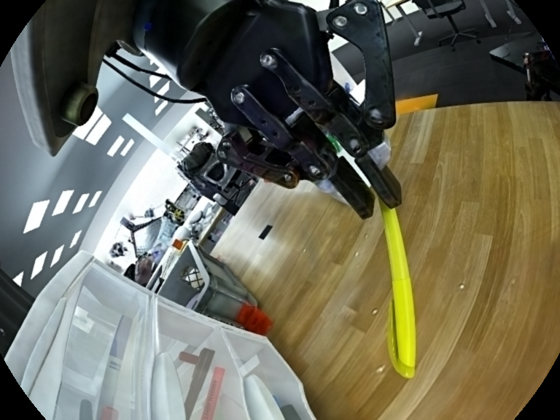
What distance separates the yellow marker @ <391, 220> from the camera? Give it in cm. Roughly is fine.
12 centimeters
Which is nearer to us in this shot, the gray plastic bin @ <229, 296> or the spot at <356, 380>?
The spot at <356, 380>
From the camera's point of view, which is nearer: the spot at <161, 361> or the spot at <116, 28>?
The spot at <116, 28>
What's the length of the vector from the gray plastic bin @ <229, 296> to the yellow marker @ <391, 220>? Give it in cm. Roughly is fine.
32 centimeters
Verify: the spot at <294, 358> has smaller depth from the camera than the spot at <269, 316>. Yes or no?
Yes
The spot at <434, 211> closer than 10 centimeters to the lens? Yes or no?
No
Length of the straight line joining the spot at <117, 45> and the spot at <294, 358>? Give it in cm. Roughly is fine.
39 centimeters
